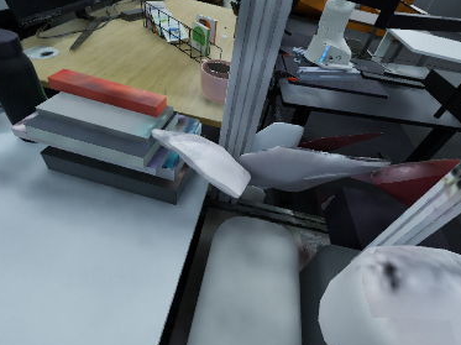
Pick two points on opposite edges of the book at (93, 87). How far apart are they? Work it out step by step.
True size ~ 22.2 cm
Endpoints: (49, 76), (165, 107)
Size in the image = sqrt((165 - 49)**2 + (107 - 76)**2) = 120 px
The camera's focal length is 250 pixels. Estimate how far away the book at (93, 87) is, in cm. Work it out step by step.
Depth = focal length * true size / size in the image = 250 * 22.2 / 120 = 46.2 cm
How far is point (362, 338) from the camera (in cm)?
18.9
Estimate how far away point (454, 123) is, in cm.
103.0
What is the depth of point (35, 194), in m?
0.477
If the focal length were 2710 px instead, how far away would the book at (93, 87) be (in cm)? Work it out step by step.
Depth = focal length * true size / size in the image = 2710 * 22.2 / 120 = 501.4 cm
